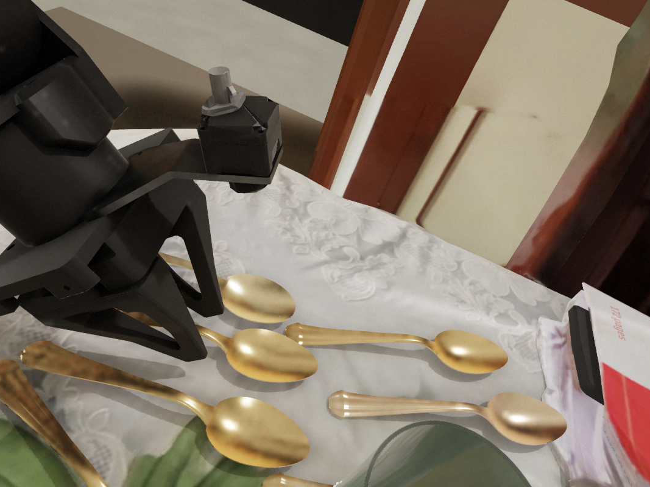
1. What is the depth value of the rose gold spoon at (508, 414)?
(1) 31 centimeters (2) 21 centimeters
1
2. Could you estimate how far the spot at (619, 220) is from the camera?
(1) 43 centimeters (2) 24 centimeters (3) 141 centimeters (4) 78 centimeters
1
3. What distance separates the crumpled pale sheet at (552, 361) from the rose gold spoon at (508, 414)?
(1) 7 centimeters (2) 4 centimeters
1
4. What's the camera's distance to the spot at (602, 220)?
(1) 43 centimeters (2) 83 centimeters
1
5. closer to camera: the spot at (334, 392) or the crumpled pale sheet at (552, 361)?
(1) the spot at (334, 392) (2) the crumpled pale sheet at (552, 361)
1
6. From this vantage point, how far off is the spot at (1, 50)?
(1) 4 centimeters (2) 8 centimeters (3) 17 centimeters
3
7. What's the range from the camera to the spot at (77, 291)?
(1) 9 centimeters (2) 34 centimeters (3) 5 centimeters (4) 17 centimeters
4
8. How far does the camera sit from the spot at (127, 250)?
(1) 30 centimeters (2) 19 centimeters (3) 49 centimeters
2
